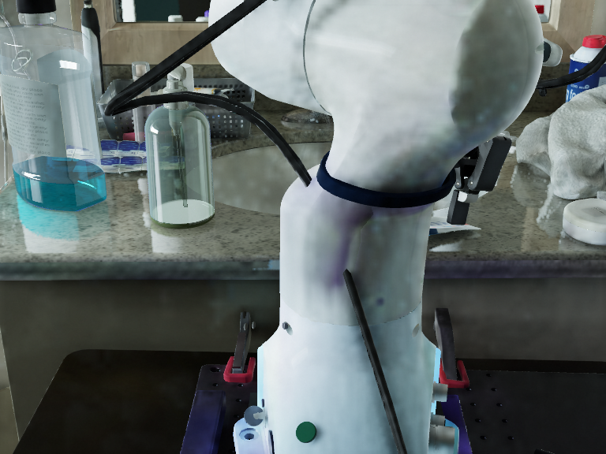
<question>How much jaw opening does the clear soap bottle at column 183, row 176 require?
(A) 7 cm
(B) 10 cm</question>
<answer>(A)</answer>
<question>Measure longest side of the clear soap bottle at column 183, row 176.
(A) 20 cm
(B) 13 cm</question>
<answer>(B)</answer>
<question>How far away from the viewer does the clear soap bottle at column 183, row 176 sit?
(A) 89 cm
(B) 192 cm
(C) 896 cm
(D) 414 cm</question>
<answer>(A)</answer>
